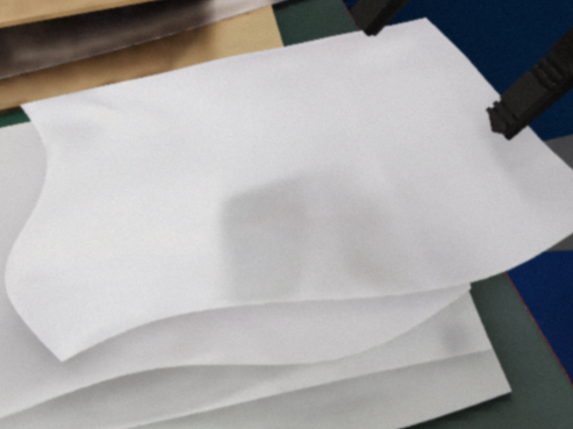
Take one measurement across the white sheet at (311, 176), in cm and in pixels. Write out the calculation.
Physical size ≈ 24.3 cm
Opposite edges: (18, 235), (534, 133)
Size in the image = sqrt((534 - 18)^2 + (235 - 133)^2) = 526 px
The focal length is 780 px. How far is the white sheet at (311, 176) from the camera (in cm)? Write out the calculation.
Distance = focal length * physical size / size in the image = 780 * 24.3 / 526 = 36.0 cm
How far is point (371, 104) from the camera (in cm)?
39.1
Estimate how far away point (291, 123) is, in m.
0.385
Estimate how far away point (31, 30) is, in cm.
57.2
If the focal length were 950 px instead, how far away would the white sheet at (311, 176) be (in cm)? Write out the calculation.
Distance = focal length * physical size / size in the image = 950 * 24.3 / 526 = 43.9 cm
